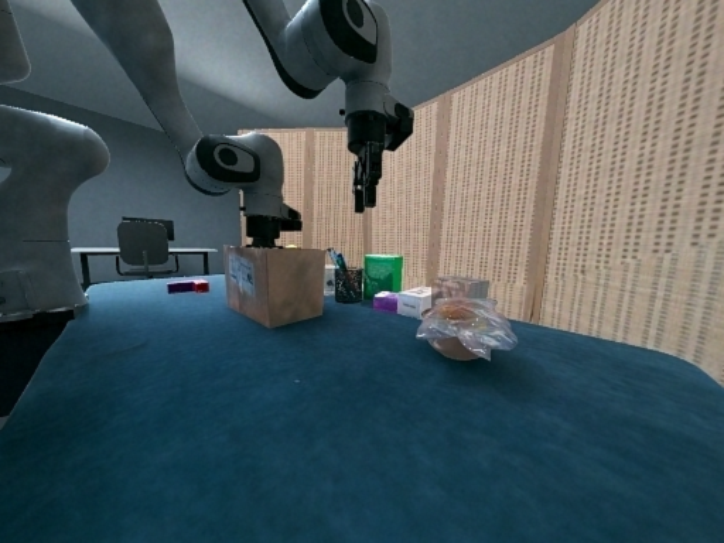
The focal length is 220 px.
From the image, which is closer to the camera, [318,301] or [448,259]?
[318,301]

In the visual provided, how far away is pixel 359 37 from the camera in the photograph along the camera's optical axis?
333 millimetres

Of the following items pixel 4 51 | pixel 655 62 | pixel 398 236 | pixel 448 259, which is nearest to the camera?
pixel 4 51

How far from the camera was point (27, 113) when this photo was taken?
1.347 ft

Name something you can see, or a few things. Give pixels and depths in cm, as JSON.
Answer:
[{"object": "clear bag", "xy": [484, 330], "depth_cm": 26.7}, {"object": "brown cardboard box", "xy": [282, 286], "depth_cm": 43.6}]

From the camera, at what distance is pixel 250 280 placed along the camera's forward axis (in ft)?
1.516

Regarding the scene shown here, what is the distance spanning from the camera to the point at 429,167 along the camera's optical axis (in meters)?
1.272

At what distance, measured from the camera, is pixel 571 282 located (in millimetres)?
801

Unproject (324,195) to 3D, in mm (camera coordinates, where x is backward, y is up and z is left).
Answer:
(-1632, 552, 273)

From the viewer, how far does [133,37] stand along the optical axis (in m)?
0.344

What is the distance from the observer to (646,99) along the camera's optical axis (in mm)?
617

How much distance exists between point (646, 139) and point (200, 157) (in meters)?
1.113

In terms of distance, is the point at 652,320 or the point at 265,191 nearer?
the point at 265,191

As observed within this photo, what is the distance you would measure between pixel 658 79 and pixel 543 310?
0.737 m

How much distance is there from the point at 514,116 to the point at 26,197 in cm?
148.5

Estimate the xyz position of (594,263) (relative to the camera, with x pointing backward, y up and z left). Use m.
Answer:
(-0.734, 0.026, -0.763)

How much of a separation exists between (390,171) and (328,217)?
1.755 ft

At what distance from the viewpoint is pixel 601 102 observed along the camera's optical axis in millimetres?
719
